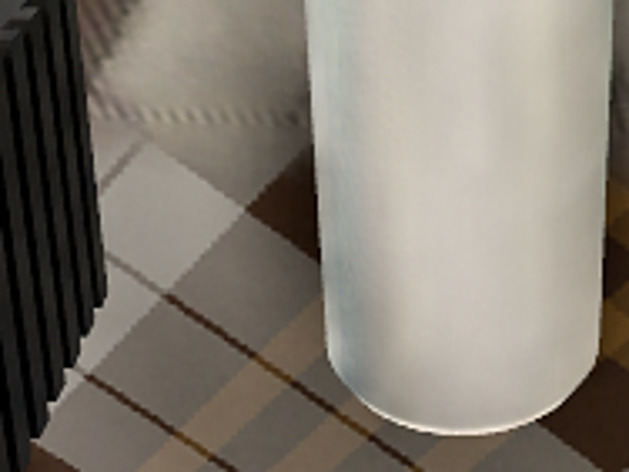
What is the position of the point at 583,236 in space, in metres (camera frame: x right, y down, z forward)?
(0.023, 0.000, 0.159)

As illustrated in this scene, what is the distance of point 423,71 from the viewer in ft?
0.479

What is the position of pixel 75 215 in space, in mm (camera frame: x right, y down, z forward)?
(-14, -1, 107)

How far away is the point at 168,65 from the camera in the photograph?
0.180 metres

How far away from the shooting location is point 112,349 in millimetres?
201

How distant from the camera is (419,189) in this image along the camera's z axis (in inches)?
5.98

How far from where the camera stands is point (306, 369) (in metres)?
0.198

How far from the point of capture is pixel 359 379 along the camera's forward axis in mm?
167

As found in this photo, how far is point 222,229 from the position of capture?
0.622ft

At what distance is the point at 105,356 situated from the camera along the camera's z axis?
0.201 meters

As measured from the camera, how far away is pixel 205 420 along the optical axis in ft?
0.671
